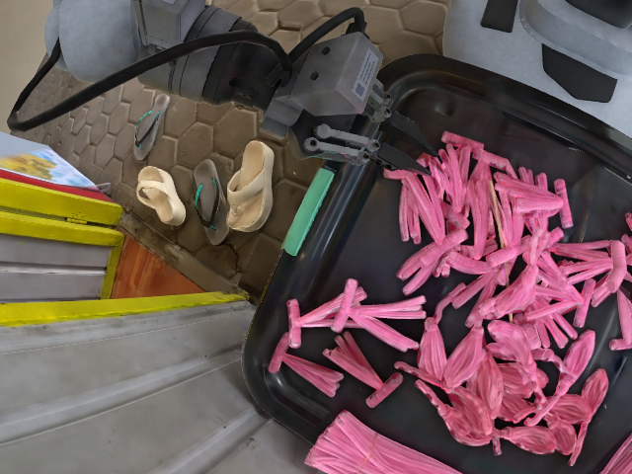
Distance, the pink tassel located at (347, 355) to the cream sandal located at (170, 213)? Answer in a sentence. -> From the pink tassel located at (347, 355) to the cream sandal located at (170, 213) it is 781 millimetres.
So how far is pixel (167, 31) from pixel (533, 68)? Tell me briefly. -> Pixel (167, 31) and pixel (533, 68) sit about 550 millimetres from each other.
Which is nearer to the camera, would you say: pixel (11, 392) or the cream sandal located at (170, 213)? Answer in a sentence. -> Out of pixel (11, 392) and the cream sandal located at (170, 213), closest to the camera is pixel (11, 392).
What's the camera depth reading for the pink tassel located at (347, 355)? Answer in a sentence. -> Measured from the camera, the pink tassel located at (347, 355) is 333 millimetres away.
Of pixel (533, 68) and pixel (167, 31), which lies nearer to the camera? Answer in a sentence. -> In the depth comparison of pixel (533, 68) and pixel (167, 31), the closer one is pixel (167, 31).
